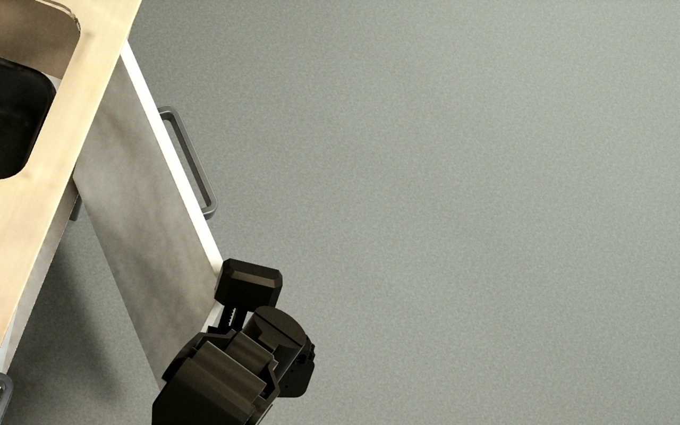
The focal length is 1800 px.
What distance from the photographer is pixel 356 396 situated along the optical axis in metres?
2.38

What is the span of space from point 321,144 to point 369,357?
0.32 m

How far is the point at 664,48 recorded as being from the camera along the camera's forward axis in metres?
2.75

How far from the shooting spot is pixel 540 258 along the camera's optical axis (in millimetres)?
2541

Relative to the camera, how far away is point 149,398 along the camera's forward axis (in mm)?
2307

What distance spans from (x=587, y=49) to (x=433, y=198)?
37.6 cm

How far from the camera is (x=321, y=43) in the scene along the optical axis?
260.2 cm

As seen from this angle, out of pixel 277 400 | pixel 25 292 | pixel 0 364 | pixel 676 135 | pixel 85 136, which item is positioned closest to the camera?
pixel 85 136

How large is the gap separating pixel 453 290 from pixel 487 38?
0.42m

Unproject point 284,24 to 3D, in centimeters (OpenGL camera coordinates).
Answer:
(-8.0, 27.2, -260.0)

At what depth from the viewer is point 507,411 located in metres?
2.43

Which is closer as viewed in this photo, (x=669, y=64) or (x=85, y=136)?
(x=85, y=136)

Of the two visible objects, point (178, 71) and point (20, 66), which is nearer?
point (20, 66)

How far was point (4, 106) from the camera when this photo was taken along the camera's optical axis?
2.05 metres

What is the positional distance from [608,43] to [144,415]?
94.1 centimetres

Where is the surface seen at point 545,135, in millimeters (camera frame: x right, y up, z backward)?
(300, 112, -2631)

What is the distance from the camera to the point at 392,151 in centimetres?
255.5

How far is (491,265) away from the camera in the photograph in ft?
8.25

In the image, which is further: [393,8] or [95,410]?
[393,8]

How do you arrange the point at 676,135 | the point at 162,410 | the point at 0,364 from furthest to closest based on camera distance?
the point at 676,135 → the point at 0,364 → the point at 162,410

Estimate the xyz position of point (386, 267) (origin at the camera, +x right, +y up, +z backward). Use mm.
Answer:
(64, -76, -2473)

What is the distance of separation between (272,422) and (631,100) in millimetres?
775

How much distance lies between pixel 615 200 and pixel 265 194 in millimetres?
522
